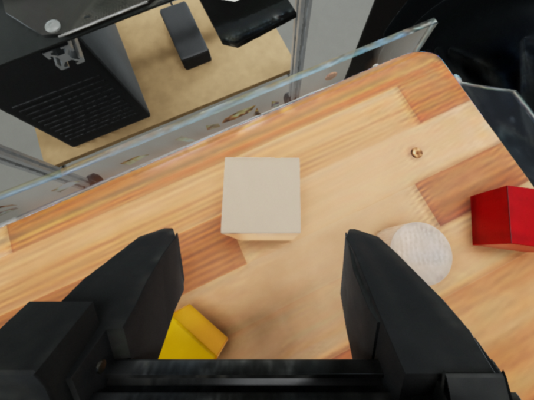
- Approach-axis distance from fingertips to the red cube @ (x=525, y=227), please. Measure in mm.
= 40
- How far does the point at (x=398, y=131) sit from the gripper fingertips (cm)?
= 13.0
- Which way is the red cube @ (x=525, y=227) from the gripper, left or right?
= right
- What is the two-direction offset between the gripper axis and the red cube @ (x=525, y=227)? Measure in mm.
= 124 to the right; 12 down
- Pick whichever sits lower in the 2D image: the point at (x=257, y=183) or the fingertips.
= The fingertips
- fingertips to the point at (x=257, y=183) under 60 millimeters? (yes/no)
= Yes
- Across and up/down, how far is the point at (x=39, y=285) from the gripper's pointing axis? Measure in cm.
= 12.5 to the left; 5.2 down
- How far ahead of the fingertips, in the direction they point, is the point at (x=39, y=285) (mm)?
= 45
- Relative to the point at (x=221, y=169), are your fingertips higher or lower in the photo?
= Lower
